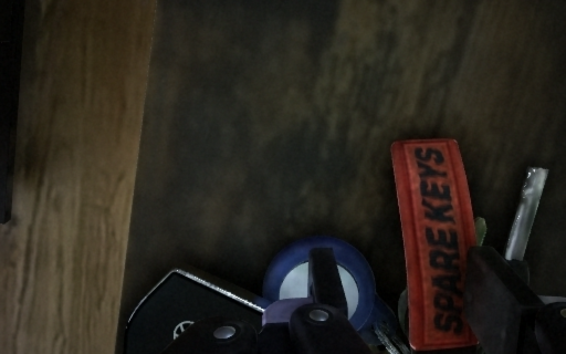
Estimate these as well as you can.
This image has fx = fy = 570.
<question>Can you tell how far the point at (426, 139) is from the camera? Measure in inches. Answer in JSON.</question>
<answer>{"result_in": 7.1}</answer>
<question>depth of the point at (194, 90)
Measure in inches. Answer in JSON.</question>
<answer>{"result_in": 7.1}</answer>
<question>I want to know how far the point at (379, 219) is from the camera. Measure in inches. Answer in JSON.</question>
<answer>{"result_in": 7.5}</answer>
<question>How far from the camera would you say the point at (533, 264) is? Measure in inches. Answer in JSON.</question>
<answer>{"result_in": 7.6}</answer>
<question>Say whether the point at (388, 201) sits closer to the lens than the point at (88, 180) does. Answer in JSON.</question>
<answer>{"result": true}</answer>
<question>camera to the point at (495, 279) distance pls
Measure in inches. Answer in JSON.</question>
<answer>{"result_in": 5.4}</answer>
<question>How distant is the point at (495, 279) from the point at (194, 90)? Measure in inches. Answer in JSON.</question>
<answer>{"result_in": 4.1}</answer>
